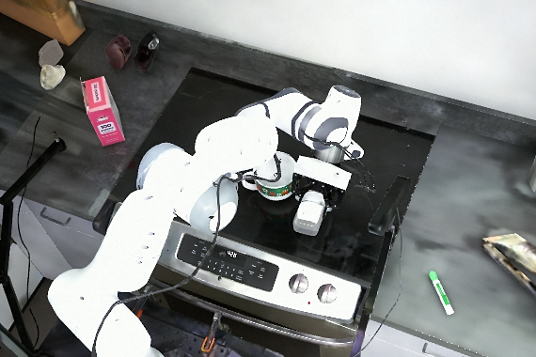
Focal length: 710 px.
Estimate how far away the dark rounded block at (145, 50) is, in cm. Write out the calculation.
Real size ≈ 12.9 cm
Opposite edges: (139, 71), (152, 33)
Size in pixels = sqrt((152 - 139)^2 + (71 - 33)^2) = 40 px
Distance = focal length * real size / size in pixels = 710 * 12.9 / 40 = 229.0 cm
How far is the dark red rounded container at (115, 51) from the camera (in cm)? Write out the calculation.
Real size ≈ 9.8 cm
Opposite edges: (109, 63), (127, 38)
Size in pixels = sqrt((127 - 109)^2 + (63 - 38)^2) = 31 px
Distance = focal length * real size / size in pixels = 710 * 9.8 / 31 = 224.5 cm
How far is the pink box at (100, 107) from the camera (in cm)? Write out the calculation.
Real size ≈ 19.4 cm
Opposite edges: (91, 79), (113, 143)
Size in pixels = sqrt((113 - 91)^2 + (143 - 79)^2) = 68 px
Distance = focal length * real size / size in pixels = 710 * 19.4 / 68 = 202.6 cm
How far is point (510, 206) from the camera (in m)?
1.929
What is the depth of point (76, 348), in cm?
181.6
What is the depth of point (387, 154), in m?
2.030
